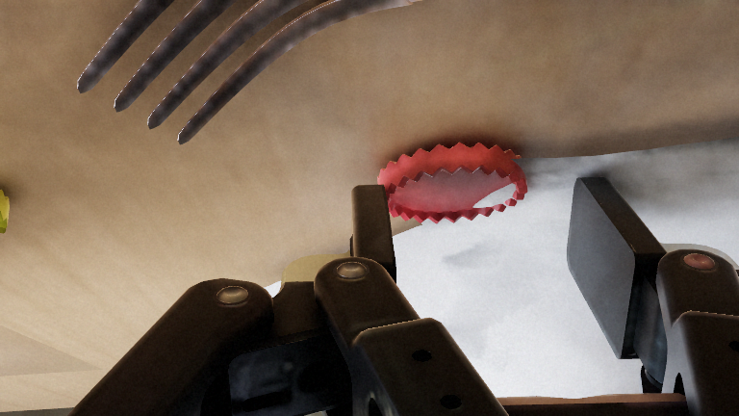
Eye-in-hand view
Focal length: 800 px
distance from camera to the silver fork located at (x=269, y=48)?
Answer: 116 mm
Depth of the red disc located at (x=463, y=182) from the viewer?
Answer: 170 mm
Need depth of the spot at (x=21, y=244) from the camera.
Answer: 206 mm
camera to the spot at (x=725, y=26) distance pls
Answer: 127 mm
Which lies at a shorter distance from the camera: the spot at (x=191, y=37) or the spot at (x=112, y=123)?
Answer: the spot at (x=191, y=37)
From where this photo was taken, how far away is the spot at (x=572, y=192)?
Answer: 172 mm
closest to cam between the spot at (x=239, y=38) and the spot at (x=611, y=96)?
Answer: the spot at (x=239, y=38)
